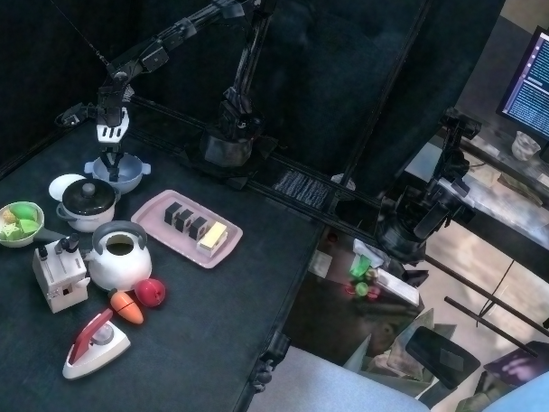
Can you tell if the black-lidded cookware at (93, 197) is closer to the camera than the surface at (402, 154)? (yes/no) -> Yes
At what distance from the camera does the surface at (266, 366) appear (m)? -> 0.649 m
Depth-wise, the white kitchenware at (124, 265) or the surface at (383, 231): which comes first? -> The white kitchenware at (124, 265)
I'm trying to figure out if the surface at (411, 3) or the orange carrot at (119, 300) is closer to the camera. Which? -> The orange carrot at (119, 300)
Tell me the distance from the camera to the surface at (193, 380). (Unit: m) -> 0.619 m
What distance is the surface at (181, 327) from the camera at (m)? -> 0.691 m
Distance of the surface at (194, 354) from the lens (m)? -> 0.657 m
